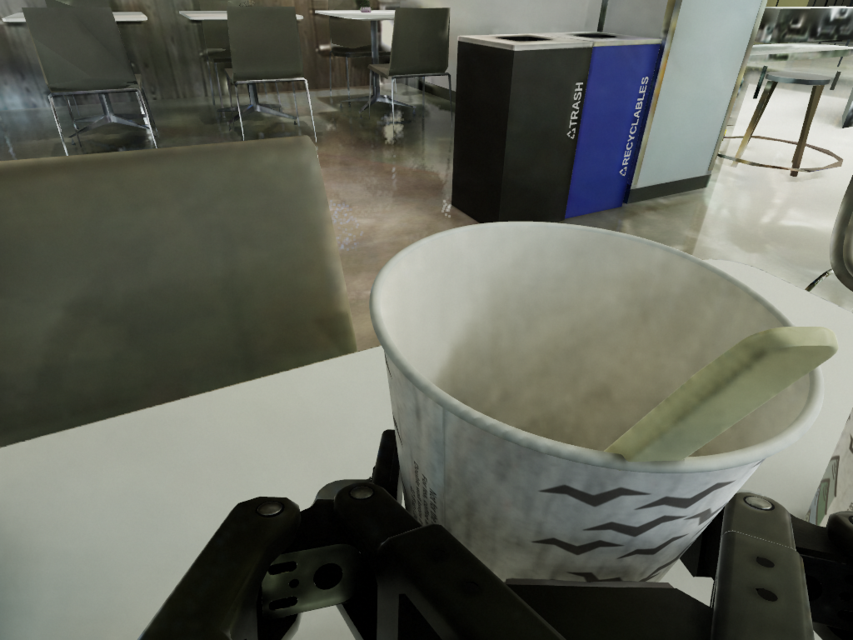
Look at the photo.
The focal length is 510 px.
end effector approach distance the spot at pixel 514,419 (millimeters)	9
end effector approach distance the spot at pixel 845,418 (millimeters)	143
end effector approach distance the spot at pixel 32,582 (millimeters)	41
Image vertical correction to aim the gripper at the spot at pixel 32,582	down
the spot at pixel 32,582 left/right of gripper	left
the spot at pixel 845,418 horizontal side vs hand	right
gripper line to the spot at pixel 514,419, vertical (wrist cam) (millimeters)	7 up
